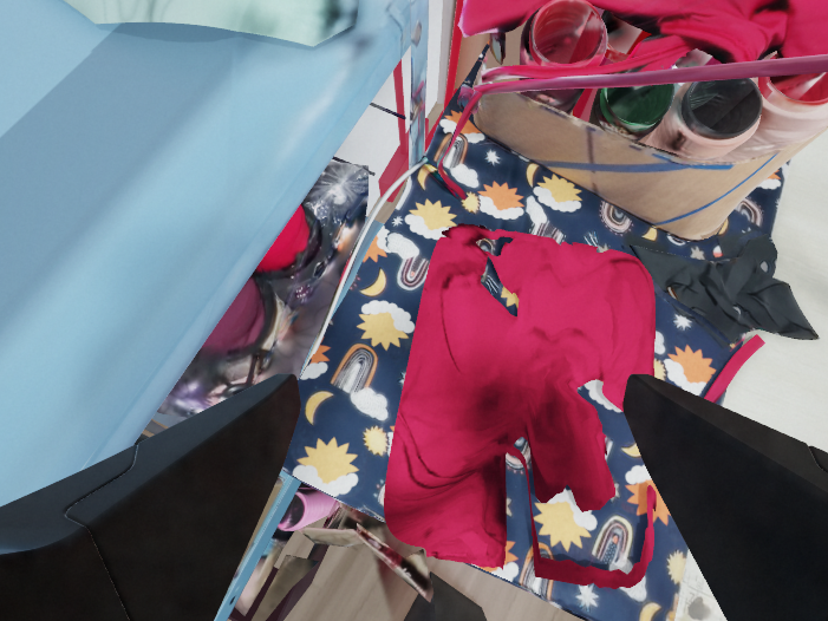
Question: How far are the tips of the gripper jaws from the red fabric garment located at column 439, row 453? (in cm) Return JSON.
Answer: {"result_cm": 20.9}

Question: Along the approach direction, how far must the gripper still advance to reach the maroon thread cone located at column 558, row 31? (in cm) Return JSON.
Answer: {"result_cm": 24.7}

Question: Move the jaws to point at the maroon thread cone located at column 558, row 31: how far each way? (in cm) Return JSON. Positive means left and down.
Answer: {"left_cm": -7.6, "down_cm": -13.3}

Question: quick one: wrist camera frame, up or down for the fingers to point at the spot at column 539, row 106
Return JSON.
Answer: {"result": "up"}

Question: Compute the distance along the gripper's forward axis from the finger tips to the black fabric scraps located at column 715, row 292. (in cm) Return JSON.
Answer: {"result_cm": 24.1}

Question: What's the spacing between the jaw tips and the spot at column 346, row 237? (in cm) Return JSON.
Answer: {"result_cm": 35.0}

